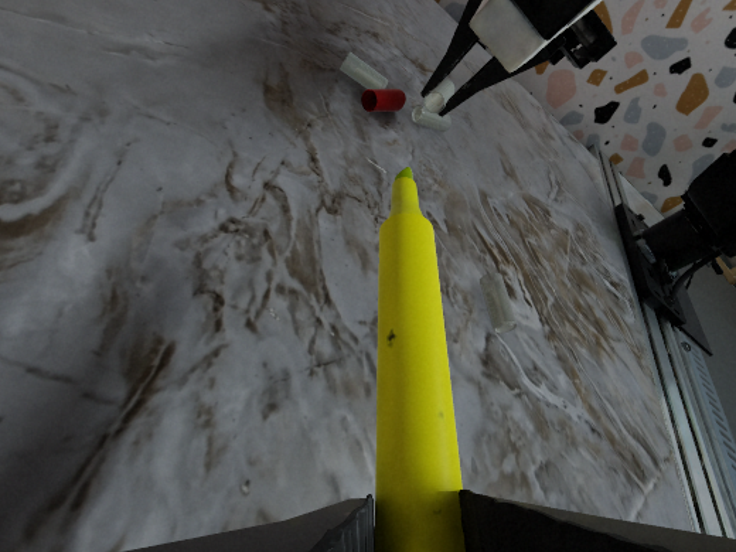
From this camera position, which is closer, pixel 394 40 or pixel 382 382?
pixel 382 382

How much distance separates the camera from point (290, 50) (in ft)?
0.936

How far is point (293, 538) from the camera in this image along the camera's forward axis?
0.028 m

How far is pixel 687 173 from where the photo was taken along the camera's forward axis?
2.306ft

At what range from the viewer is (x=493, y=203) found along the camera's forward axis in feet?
1.124

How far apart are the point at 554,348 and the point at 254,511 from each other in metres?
0.224

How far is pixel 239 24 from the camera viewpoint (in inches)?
10.46

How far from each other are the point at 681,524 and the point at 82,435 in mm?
336

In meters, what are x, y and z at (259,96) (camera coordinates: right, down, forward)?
(-0.064, -0.108, 0.238)

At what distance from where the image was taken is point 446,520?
6.1 cm

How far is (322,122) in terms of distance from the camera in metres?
0.260

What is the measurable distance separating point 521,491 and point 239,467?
0.138m

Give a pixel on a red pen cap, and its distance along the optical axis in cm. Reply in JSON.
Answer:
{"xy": [394, 96], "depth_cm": 30.3}

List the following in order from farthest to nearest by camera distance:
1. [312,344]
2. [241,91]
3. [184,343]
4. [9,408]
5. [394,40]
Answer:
1. [394,40]
2. [241,91]
3. [312,344]
4. [184,343]
5. [9,408]

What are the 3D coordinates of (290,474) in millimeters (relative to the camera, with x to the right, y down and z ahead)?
(-26, 69, 140)

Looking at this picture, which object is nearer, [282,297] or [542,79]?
[282,297]

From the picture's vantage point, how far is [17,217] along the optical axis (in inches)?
5.32

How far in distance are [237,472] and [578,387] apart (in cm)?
23.2
